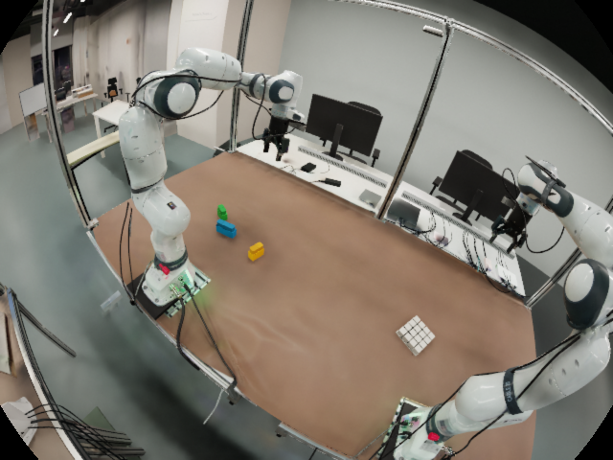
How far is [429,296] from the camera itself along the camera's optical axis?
1.02 m

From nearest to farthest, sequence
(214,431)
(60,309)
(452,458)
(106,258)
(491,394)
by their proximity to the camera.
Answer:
(491,394), (452,458), (106,258), (214,431), (60,309)

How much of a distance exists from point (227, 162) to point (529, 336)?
2.23 metres

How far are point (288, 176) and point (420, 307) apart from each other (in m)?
1.11

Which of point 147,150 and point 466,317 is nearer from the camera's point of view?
point 147,150

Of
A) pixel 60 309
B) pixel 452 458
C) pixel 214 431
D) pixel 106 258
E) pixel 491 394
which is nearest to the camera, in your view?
pixel 491 394

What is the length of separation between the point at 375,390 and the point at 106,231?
1.35 meters

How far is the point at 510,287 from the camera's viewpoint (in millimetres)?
1178

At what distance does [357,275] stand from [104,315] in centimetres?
173.3

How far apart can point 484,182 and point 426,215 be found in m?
0.53

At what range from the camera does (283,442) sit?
98.2cm

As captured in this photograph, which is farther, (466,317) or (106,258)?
(466,317)

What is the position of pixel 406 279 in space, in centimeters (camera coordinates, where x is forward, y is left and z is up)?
(107.6, -47.7, -23.5)

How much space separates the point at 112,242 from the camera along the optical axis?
2.889 feet

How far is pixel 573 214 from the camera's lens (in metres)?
0.29

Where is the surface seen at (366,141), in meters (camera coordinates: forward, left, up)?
(1.763, -0.464, 0.687)

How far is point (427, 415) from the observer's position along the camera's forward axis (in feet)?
1.67

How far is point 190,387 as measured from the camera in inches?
43.54

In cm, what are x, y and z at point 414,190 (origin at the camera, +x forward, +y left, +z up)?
(185.3, -88.8, 32.8)

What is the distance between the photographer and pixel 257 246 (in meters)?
0.98

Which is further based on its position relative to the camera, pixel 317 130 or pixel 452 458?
pixel 317 130

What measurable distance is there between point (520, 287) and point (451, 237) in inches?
26.46

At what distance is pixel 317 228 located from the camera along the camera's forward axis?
4.040 ft
